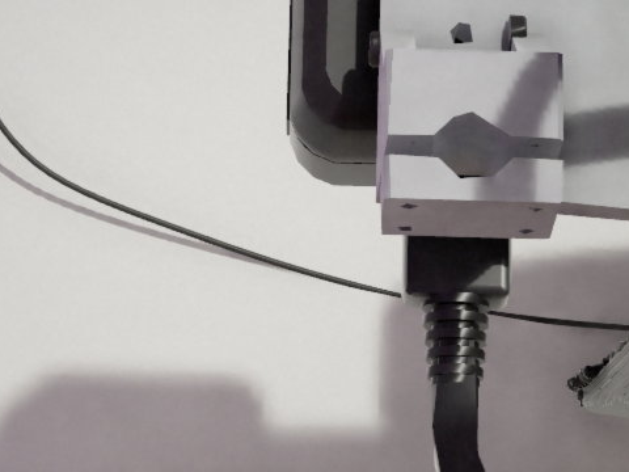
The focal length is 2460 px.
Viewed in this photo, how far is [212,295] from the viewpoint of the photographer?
43.9 centimetres

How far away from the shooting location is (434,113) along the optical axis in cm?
27.0

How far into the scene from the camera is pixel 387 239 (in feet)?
1.450

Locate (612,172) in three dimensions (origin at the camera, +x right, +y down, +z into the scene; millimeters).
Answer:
(36, -8, 294)

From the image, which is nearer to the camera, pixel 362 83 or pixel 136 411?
pixel 362 83

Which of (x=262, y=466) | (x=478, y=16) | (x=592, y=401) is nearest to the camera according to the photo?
(x=478, y=16)

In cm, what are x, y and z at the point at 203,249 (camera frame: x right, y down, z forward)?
(-2.0, 0.2, 44.1)

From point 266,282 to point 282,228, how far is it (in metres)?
0.010

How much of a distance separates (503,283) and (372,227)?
141mm

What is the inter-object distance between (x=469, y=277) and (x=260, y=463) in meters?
0.135

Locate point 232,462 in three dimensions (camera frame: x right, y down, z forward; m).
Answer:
(-0.014, 0.040, 0.430)

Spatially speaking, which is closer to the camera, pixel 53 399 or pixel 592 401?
pixel 592 401

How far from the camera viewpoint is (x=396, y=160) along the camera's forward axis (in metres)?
0.269

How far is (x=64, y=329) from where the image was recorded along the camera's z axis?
1.433 ft

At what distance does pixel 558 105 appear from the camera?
0.271 m

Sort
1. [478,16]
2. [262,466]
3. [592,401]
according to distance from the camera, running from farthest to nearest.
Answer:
[262,466] > [592,401] > [478,16]

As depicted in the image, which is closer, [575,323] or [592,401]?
[592,401]

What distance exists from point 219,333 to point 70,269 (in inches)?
1.16

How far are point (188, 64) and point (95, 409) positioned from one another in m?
0.066

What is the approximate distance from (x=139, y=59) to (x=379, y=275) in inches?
2.36

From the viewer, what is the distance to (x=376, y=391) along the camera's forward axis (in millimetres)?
434

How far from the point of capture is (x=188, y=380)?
0.434 m

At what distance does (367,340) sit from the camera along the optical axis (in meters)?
0.437
